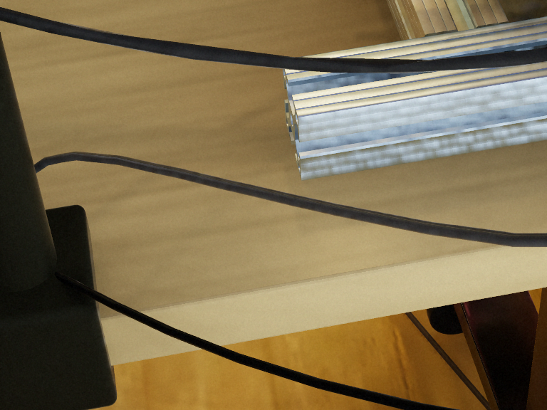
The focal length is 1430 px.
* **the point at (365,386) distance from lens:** 151.3 cm
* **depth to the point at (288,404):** 150.3 cm
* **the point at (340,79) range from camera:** 61.7 cm
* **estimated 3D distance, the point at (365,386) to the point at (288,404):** 8.4 cm
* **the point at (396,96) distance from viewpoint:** 59.5 cm
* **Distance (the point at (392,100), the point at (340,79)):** 3.2 cm
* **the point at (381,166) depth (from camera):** 61.9 cm
